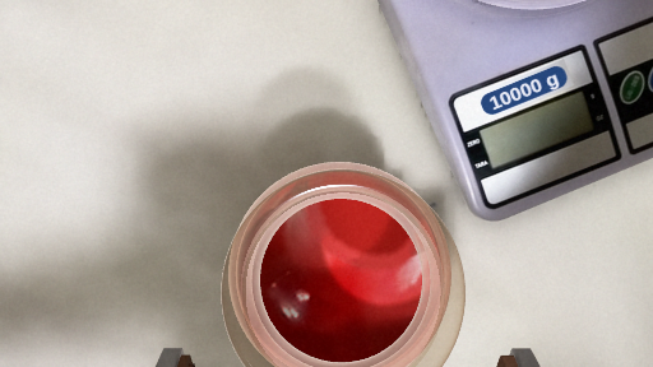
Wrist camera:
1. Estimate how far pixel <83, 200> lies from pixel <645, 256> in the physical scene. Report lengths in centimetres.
About 28.6 centimetres apart.
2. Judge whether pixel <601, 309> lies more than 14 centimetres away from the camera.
yes
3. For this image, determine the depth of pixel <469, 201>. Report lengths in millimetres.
It's 215 millimetres away.
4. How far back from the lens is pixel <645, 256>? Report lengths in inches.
The depth is 8.8 inches.
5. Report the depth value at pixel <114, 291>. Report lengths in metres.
Close to 0.222 metres.
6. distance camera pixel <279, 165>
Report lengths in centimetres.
Maybe 22.7 centimetres.
